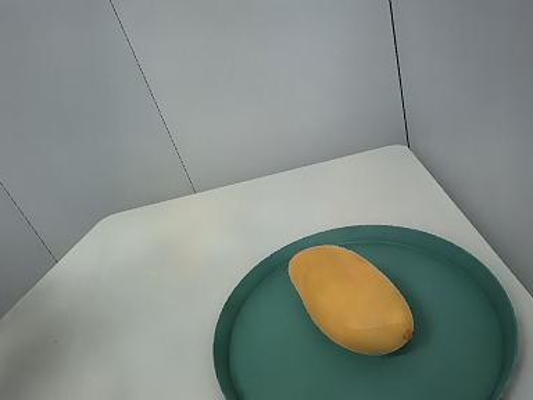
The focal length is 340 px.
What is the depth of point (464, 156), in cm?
34.5
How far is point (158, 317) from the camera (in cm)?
36.0
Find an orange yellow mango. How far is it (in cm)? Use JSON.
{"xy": [353, 284], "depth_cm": 23.5}
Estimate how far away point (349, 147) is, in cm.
59.4
